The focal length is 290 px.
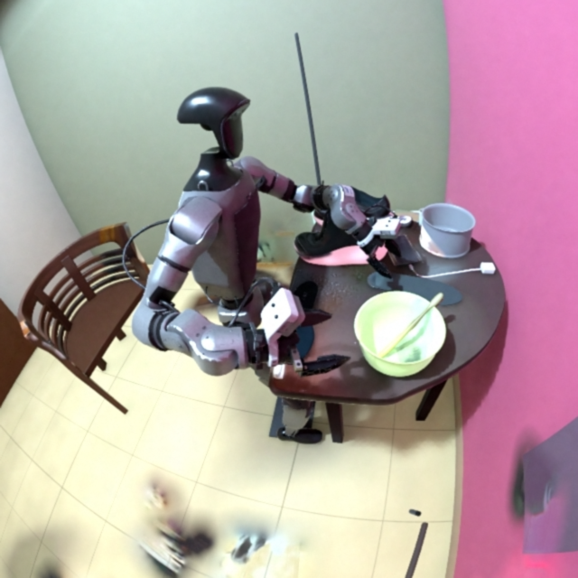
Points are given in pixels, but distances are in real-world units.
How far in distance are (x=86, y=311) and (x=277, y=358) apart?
5.439ft

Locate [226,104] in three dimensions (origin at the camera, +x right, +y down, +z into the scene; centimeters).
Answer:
(-10.9, -32.1, 43.3)

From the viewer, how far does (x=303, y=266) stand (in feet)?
2.89

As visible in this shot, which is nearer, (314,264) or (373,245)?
(373,245)

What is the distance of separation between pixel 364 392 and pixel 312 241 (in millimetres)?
480

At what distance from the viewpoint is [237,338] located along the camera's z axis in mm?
377

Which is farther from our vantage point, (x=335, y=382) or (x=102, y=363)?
(x=102, y=363)

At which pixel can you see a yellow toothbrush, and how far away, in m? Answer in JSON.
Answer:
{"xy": [390, 347], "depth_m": 0.589}

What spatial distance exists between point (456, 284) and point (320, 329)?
15.62 inches

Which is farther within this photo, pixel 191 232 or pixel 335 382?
pixel 335 382

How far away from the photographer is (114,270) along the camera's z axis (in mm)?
1553

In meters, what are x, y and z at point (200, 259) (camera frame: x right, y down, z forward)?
(-0.191, -0.063, 0.609)

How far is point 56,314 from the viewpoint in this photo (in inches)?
51.33

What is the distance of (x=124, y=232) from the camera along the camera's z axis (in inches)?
54.05

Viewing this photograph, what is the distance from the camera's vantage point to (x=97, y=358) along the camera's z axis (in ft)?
4.01

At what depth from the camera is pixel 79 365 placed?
1182 millimetres

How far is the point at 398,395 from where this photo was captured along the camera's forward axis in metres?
0.53

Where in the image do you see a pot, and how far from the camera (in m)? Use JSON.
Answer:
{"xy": [452, 222], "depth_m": 0.867}

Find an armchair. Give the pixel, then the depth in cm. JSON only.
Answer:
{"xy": [88, 344], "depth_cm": 128.1}

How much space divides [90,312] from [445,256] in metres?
1.81
